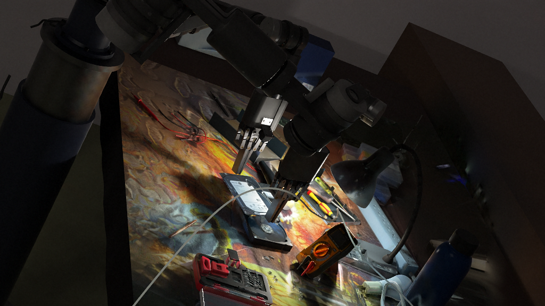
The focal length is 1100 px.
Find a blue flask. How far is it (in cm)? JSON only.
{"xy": [446, 280], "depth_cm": 234.3}
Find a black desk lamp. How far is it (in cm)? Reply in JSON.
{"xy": [347, 176], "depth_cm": 248.1}
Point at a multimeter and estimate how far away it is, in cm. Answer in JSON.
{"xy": [330, 257], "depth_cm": 239.8}
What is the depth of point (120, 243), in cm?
224.9
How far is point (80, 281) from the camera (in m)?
3.248
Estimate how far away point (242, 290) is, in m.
2.202
